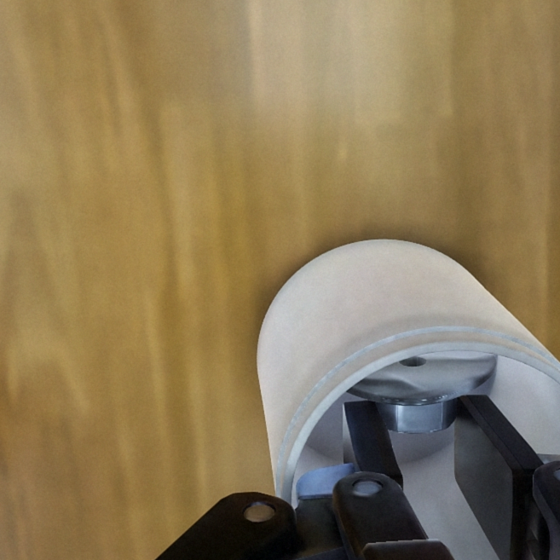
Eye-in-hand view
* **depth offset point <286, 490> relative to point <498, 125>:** -69 mm
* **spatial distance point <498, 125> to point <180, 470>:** 139 mm
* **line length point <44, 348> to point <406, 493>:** 113 mm
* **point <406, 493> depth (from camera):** 204 mm
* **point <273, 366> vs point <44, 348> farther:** point <44, 348>
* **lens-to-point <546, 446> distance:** 170 mm
